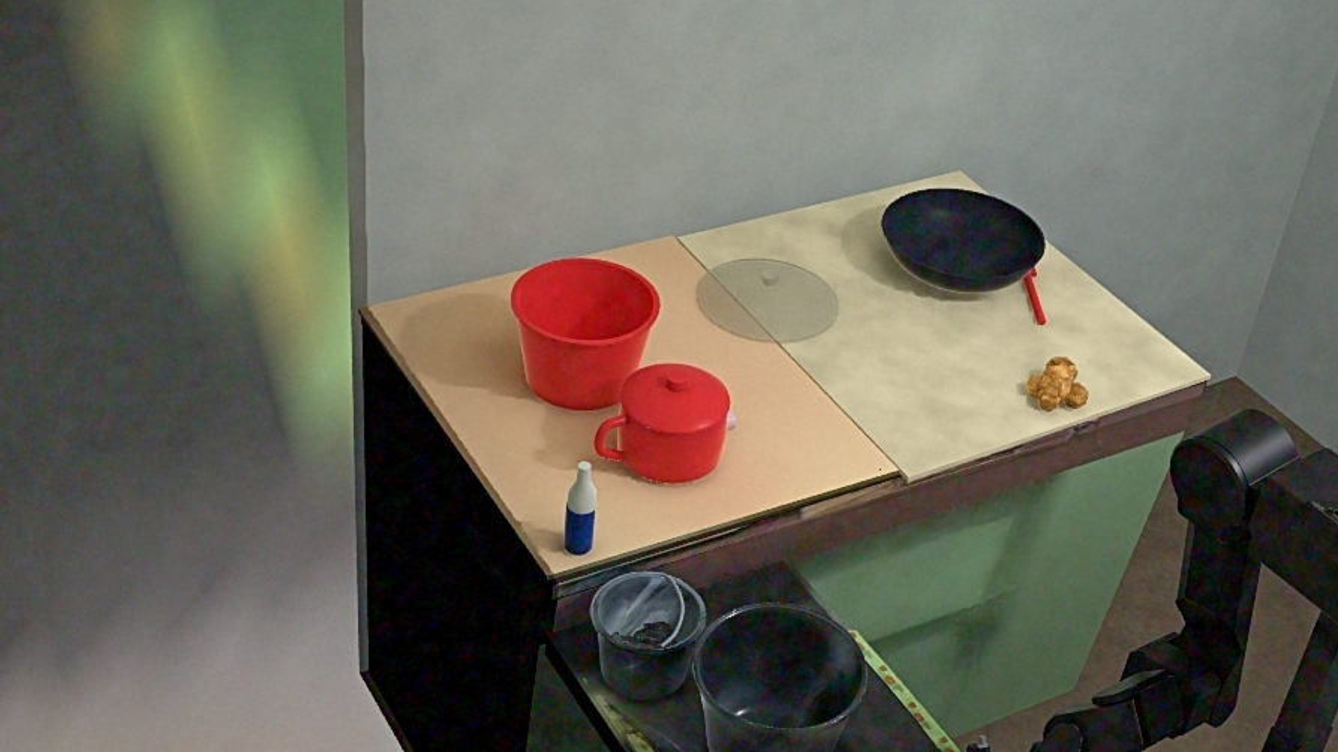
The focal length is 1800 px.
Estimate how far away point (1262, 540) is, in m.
2.147
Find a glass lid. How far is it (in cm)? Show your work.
Pixel: (742, 286)
Opposite edges: (697, 301), (837, 301)
Size in the image = 837 - 697 = 140 px
Real size ≈ 25.1 cm
Depth = focal length × real size / size in the image = 1800 × 25.1 / 140 = 322.7 cm
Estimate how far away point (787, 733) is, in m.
2.297
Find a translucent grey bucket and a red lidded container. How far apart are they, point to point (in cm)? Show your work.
Translucent grey bucket: at (654, 589), depth ≈ 258.4 cm
Red lidded container: at (673, 411), depth ≈ 268.7 cm
Difference across the image ≈ 25.1 cm
Depth difference = 268.7 - 258.4 = 10.3 cm
Distance = √(difference across the image² + depth difference²) = √(25.1² + 10.3²) = 27.1 cm
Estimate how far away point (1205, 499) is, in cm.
219.8
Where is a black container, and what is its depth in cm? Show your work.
Pixel: (752, 701)
Opposite edges: (694, 677), (867, 677)
Size in the image = 867 - 694 = 173 px
Real size ≈ 23.1 cm
Depth = focal length × real size / size in the image = 1800 × 23.1 / 173 = 240.3 cm
